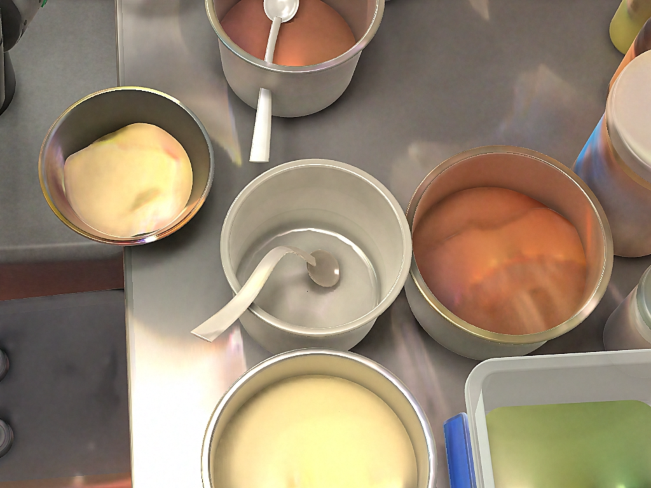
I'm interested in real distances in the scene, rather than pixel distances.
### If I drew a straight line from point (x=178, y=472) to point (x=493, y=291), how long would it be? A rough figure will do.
11 inches

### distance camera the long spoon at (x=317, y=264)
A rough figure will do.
40 inches

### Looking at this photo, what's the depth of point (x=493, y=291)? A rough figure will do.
39 inches

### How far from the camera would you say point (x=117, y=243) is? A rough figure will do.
38 inches

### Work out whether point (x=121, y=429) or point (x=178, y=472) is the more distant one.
Point (x=121, y=429)

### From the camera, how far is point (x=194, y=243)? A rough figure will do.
40 inches

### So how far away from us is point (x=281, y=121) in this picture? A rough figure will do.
42 inches

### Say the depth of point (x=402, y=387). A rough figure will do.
35 inches

